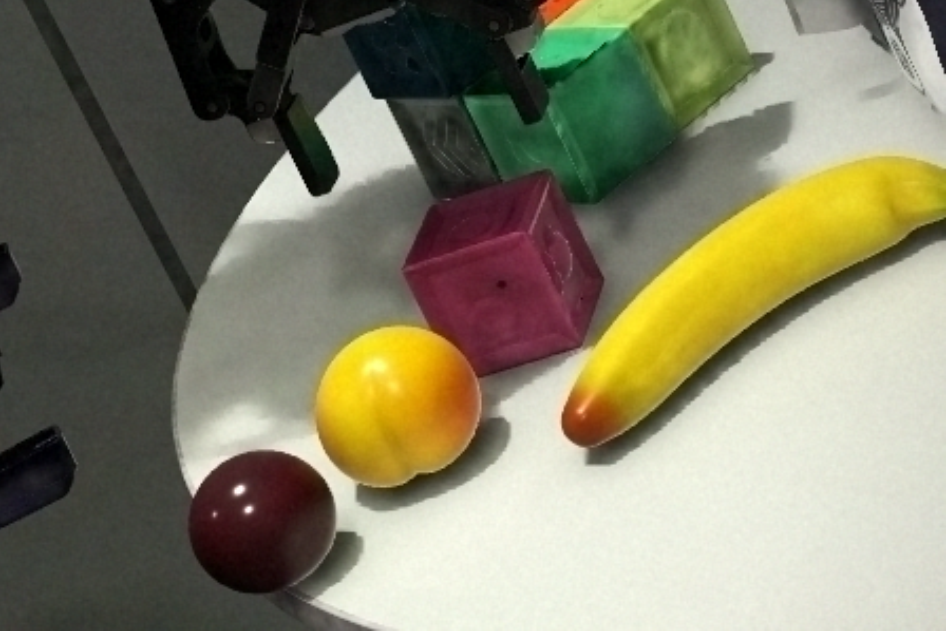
Compared to 11 centimetres, is the dark red fruit located at 260,547 wider? Write 1 for yes and 0 for no. 0
how wide the yellow fruit located at 400,397 is (centimetres)? Just about 6 centimetres.
Please tell me whether the light green building block located at 680,24 or the dark red fruit located at 260,547 is farther from the camera. The light green building block, by depth.
Range to the yellow banana located at 719,290 (centimetres)? Maybe 146 centimetres.
